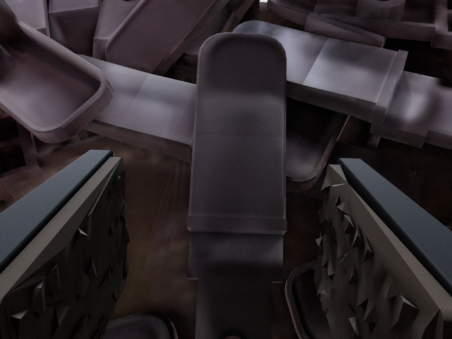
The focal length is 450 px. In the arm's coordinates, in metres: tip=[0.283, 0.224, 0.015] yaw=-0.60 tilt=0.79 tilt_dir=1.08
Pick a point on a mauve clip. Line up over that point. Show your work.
Mauve clip: at (241, 148)
Going straight down, the gripper lands at: (229, 248)
Error right in the picture ≈ 0.003 m
Error up in the picture ≈ 0.019 m
Picture right, in the arm's axes = (cos(yaw), sin(yaw)) = (cos(-0.60), sin(-0.60)) = (0.825, -0.565)
Picture up, in the arm's axes = (-sin(yaw), cos(yaw)) = (0.565, 0.825)
Move = error right × picture right + error up × picture up = 0.003 × (0.825, -0.565) + 0.019 × (0.565, 0.825) = (0.013, 0.014) m
Goal = tip + move = (0.283, 0.224) + (0.013, 0.014) = (0.296, 0.238) m
Distance to move = √(0.013² + 0.014²) = 0.019 m
Lined up already (within 0.02 m)? 0.019 < 0.02, so yes
